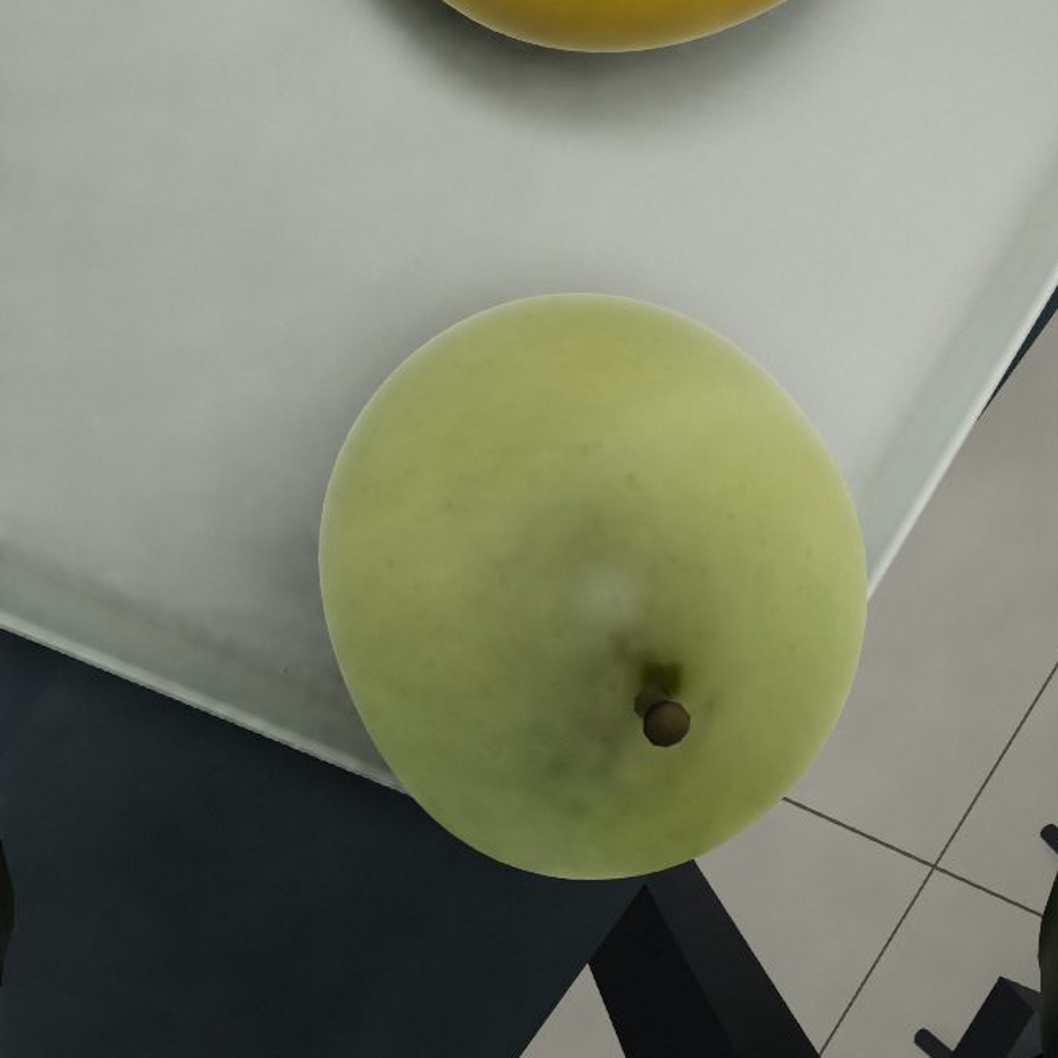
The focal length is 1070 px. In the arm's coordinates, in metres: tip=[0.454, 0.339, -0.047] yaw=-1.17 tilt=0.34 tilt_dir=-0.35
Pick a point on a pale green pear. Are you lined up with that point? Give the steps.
Pale green pear: pixel (541, 586)
Spot straight below the gripper: (487, 766)
Gap right in the image ≈ 0.005 m
Gap up in the image ≈ 0.022 m
Image right, in the arm's axes = (cos(yaw), sin(yaw)) = (cos(-1.17), sin(-1.17)) = (0.390, -0.921)
Image up, in the arm's axes = (-sin(yaw), cos(yaw)) = (0.921, 0.390)
Move = gap right · image right + gap up · image up = 0.005 · (0.390, -0.921) + 0.022 · (0.921, 0.390) = (0.022, 0.004) m
Target = tip + move = (0.454, 0.339) + (0.022, 0.004) = (0.476, 0.343) m
Distance to move = √(0.022² + 0.004²) = 0.022 m
Lined up (within 0.02 m)? 0.022 ≥ 0.02, so no
